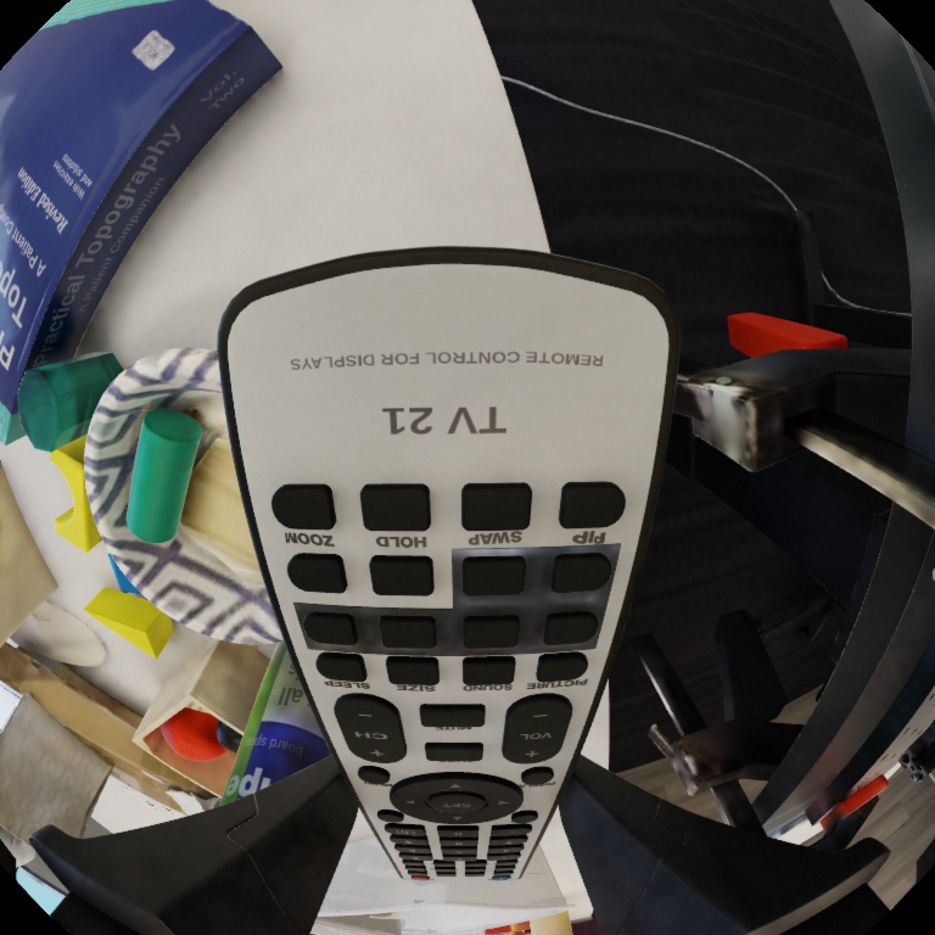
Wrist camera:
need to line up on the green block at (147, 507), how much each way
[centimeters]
Left 14.7cm and up 5.2cm.
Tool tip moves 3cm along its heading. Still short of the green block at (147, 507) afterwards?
Yes.
